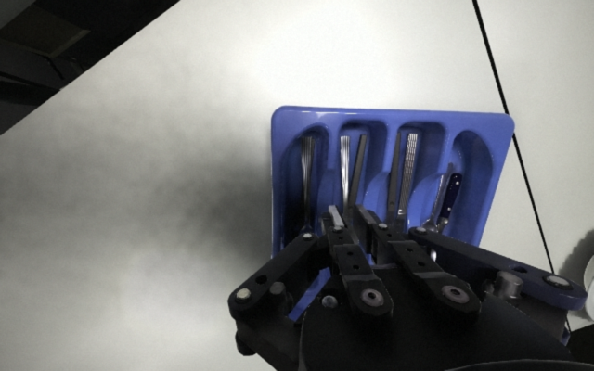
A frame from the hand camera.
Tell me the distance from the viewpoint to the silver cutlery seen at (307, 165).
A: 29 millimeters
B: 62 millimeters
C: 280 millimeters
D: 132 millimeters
C
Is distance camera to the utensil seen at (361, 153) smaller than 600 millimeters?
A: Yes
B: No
A
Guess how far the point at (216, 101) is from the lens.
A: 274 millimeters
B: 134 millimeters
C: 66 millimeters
A
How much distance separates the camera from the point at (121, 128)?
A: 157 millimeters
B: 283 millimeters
B
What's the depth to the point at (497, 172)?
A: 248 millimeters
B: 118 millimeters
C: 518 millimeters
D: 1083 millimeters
A
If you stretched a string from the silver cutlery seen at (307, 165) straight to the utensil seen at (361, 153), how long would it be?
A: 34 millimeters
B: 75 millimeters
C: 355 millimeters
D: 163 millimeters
B
